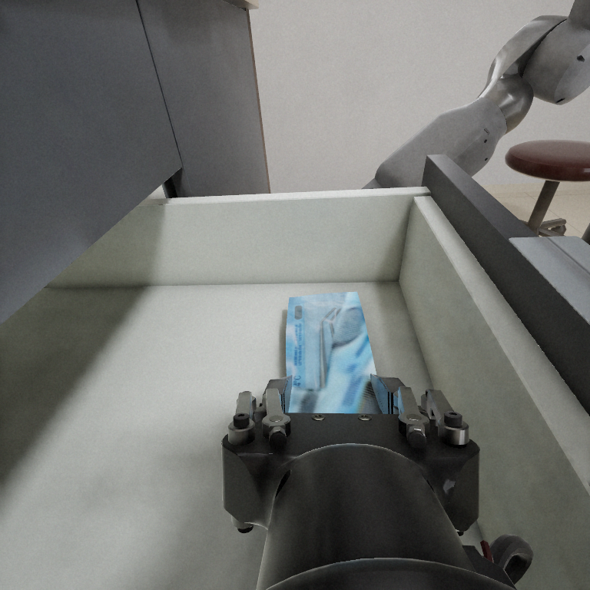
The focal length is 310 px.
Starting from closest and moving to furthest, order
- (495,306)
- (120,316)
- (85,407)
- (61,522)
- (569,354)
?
(569,354) → (495,306) → (61,522) → (85,407) → (120,316)

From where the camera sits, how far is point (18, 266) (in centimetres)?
15.3

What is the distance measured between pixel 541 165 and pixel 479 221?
4.186 feet

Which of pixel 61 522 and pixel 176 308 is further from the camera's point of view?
pixel 176 308

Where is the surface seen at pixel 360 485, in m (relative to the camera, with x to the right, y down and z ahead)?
(0.015, 0.043, 0.070)

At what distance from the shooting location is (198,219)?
32.8 cm

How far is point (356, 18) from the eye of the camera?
61.82 inches

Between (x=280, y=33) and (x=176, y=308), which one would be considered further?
(x=280, y=33)

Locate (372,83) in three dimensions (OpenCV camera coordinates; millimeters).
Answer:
(427, -1169, 1733)

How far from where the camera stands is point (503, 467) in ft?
0.49

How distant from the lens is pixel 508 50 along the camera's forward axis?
457 millimetres

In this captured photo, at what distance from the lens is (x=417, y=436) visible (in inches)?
4.30

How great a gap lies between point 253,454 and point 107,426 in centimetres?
19.4

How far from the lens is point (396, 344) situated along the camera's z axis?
11.26 inches

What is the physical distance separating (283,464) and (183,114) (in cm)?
35.9

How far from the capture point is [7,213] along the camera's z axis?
14.7 centimetres

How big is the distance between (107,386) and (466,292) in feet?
0.95
